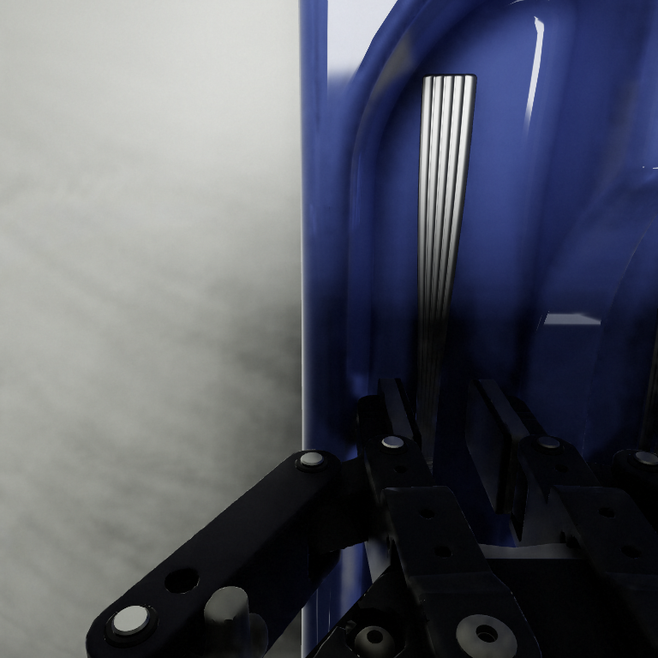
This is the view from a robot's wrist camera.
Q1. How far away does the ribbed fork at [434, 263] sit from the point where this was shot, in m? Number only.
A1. 0.160

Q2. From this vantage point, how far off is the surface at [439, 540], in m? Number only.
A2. 0.085

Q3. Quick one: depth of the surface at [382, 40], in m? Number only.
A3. 0.105

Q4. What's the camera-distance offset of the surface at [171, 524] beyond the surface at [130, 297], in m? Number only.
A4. 0.030

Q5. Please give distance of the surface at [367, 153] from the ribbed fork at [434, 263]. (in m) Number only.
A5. 0.041

